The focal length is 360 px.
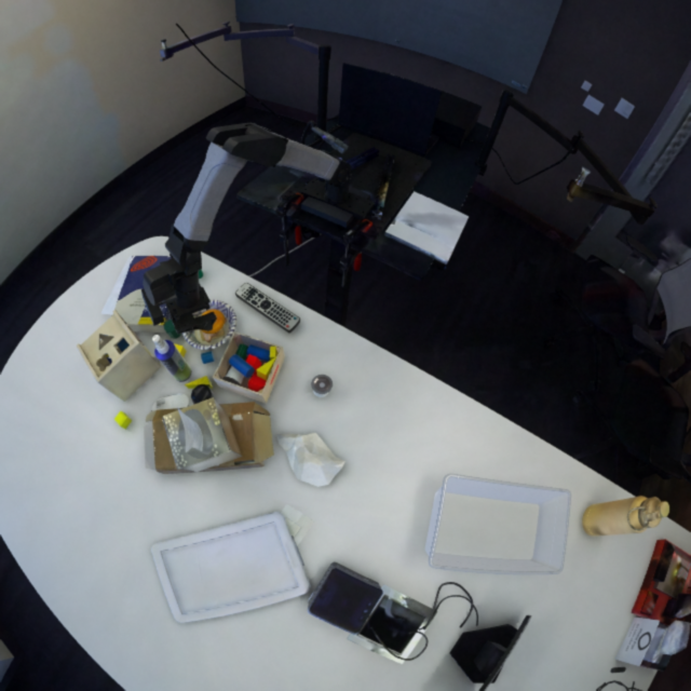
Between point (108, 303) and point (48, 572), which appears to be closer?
point (48, 572)

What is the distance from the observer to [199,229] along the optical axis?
24.13 inches

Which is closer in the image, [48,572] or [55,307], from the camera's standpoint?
[48,572]

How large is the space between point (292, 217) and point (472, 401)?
68.7cm

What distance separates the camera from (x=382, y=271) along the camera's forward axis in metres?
2.00

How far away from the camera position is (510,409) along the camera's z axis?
5.499 feet

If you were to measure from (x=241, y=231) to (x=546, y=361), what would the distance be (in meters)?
1.97

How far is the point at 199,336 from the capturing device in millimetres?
913

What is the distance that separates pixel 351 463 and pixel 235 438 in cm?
26.8

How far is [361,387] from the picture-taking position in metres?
0.89

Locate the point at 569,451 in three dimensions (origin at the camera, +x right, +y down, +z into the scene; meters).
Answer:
(1.180, 0.560, 1.585)

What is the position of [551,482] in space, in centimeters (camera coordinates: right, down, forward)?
(54.2, 36.0, 79.4)

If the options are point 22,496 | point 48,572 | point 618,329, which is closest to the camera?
point 48,572

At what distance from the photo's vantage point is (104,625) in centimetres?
54.3

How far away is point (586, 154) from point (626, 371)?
1098 mm

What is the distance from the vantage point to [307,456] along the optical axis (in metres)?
0.78

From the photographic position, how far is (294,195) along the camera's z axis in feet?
3.03
